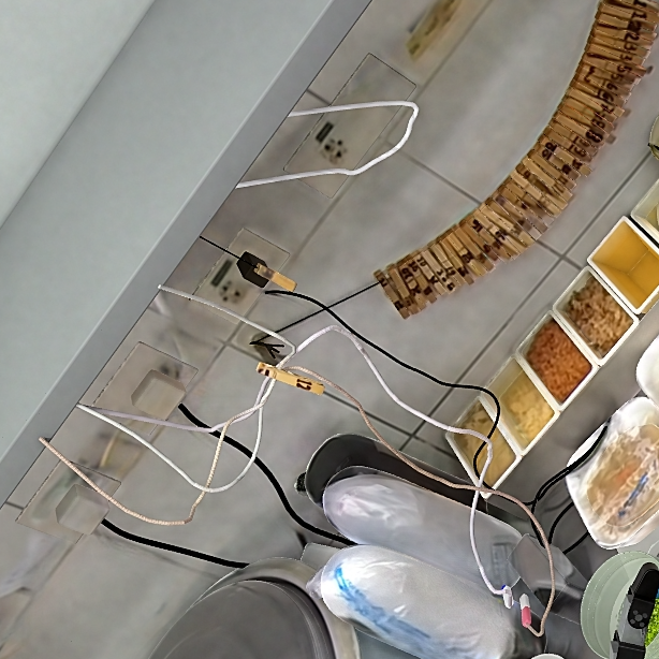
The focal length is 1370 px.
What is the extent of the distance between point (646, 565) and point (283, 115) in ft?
1.59

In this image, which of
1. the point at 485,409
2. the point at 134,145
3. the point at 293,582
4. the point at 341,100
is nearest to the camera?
the point at 134,145

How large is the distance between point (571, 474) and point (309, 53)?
0.72 m

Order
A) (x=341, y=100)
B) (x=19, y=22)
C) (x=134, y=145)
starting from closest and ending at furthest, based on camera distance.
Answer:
1. (x=134, y=145)
2. (x=19, y=22)
3. (x=341, y=100)

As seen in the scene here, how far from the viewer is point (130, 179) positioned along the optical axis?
3.998 ft

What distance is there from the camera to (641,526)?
1484 mm

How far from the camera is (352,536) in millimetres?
1519

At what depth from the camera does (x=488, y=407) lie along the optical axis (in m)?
1.72

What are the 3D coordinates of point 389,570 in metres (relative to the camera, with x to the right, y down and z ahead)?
(0.063, 0.256, 1.449)

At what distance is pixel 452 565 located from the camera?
159.2 centimetres

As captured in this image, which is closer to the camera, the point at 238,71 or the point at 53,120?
the point at 238,71

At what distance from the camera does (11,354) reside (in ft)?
4.16

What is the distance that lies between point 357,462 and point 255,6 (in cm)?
65.4

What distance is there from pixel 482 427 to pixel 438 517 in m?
0.20

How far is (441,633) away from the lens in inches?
58.72

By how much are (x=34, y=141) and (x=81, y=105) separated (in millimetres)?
60

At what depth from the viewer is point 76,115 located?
54.97 inches

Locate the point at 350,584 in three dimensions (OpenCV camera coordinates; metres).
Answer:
(0.022, 0.270, 1.445)

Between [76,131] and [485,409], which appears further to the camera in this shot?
[485,409]

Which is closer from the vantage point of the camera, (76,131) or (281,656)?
(76,131)

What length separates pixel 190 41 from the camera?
124.3cm

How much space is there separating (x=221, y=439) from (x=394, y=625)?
0.35m

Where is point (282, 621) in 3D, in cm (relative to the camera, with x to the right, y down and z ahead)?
(-5.2, 32.4, 151.6)
